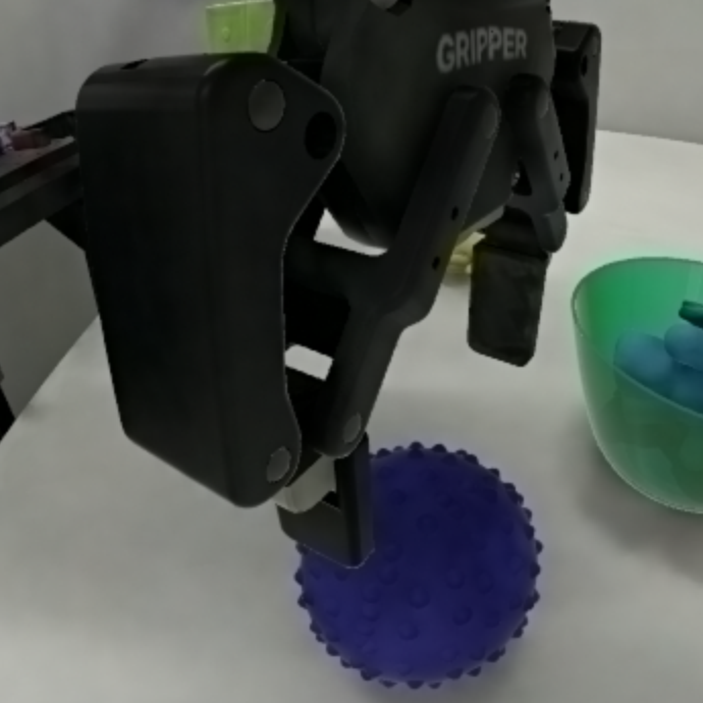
Report the depth value at the purple ball at [485, 557]. (Unit: millimetres) Tell me briefly.
Answer: Roughly 165 mm.
How far off is the point at [251, 68] from whoever took this picture? (Unit: millimetres) Tell me briefly.
Answer: Roughly 58 mm.
From where the camera stands, is the point at [634, 64] or the point at [327, 693] closer? Tell me briefly.
Answer: That would be the point at [327, 693].
Compute the depth of the point at [598, 463] in camera coordinates. (Unit: millimetres) Tell me briefly.
Answer: It's roughly 294 mm from the lens.
